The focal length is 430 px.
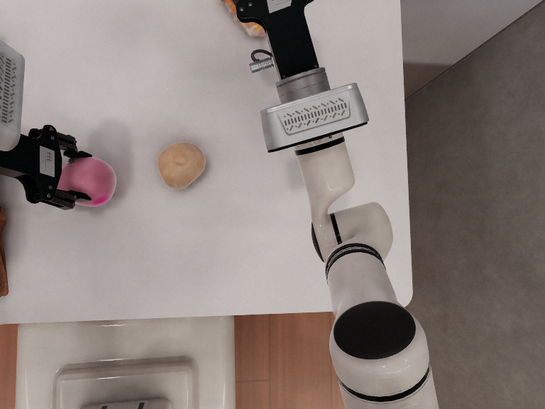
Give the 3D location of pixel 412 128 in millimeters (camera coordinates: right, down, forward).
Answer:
(464, -253, 1440)

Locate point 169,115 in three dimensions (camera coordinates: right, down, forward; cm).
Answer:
(-15.4, -13.3, 64.9)

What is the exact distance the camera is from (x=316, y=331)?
1405 mm

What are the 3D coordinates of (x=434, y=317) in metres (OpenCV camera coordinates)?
(0.489, 0.341, 1.311)

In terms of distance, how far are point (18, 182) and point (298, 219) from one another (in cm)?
40.1

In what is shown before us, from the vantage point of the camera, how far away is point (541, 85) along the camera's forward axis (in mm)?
916

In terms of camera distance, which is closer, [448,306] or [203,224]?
[203,224]

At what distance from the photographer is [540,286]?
920 millimetres

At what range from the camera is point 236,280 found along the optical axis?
0.642 meters

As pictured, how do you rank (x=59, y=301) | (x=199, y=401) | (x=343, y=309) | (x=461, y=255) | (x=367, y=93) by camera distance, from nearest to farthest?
(x=343, y=309), (x=59, y=301), (x=367, y=93), (x=199, y=401), (x=461, y=255)

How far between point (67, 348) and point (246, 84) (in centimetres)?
73.2

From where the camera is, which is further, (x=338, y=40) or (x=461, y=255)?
(x=461, y=255)

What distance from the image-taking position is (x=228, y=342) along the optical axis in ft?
3.472

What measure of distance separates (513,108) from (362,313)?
0.890 m

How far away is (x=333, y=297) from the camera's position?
15.32 inches

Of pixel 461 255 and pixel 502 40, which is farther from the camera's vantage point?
pixel 461 255

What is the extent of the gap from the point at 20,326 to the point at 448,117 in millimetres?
1223

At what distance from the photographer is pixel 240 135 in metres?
0.666

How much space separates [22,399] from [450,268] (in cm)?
112.0

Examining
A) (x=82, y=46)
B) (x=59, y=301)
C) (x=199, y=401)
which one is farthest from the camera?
(x=199, y=401)

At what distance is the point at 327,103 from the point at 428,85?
3.562ft

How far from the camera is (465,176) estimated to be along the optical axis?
116.8 cm

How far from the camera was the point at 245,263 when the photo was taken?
0.647m
